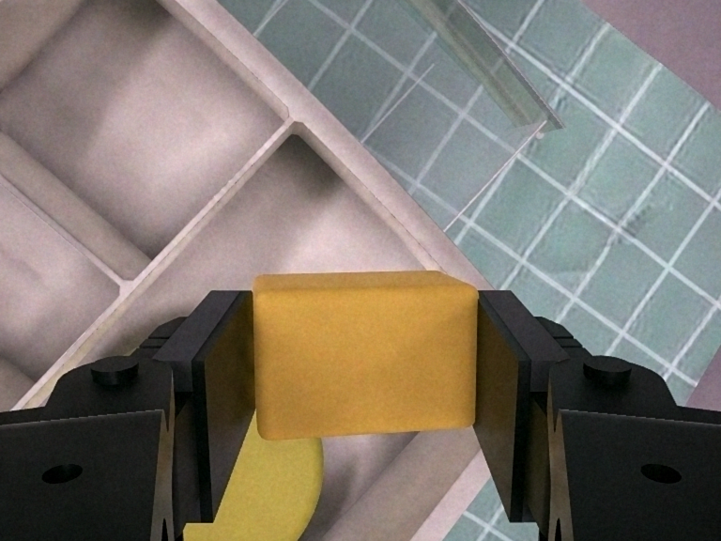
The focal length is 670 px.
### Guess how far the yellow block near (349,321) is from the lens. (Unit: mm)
104 mm from the camera.

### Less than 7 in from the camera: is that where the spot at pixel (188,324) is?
yes

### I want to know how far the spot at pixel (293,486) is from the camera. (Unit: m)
Depth: 0.170 m.

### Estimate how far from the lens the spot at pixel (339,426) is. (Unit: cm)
The camera is 10.6 cm from the spot at pixel (339,426).

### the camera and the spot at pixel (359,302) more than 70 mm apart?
yes

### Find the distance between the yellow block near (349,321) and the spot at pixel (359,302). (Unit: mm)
It comes to 3 mm.

